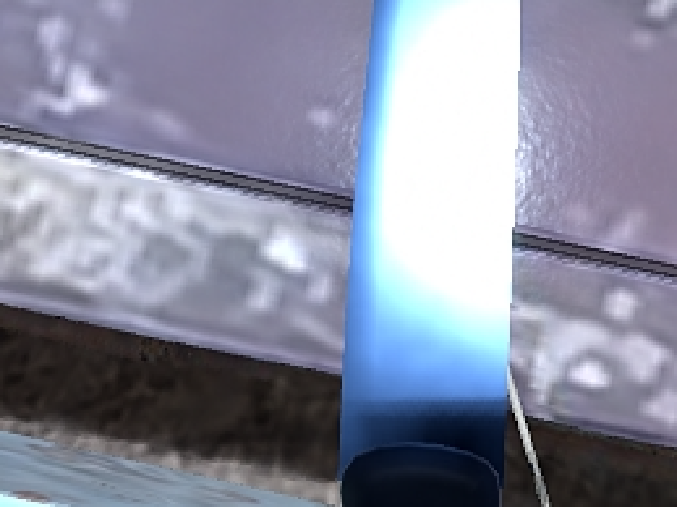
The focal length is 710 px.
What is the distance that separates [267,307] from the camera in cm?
16.0

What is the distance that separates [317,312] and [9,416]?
1.793 ft

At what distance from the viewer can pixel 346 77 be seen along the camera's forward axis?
153mm

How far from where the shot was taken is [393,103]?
0.098 m

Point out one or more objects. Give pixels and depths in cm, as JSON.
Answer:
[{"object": "black handled knife", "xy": [461, 9], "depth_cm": 9.8}]

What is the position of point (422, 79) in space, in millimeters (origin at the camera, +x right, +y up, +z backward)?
(12, 23, -98)

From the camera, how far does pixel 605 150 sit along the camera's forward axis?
14.5cm

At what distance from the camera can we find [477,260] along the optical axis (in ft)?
0.307

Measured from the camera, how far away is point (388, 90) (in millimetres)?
98

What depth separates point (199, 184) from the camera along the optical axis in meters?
0.165

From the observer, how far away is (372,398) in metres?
0.093

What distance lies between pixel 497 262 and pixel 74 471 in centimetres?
13.3

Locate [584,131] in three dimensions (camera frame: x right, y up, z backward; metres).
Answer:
(0.052, 0.026, -0.146)
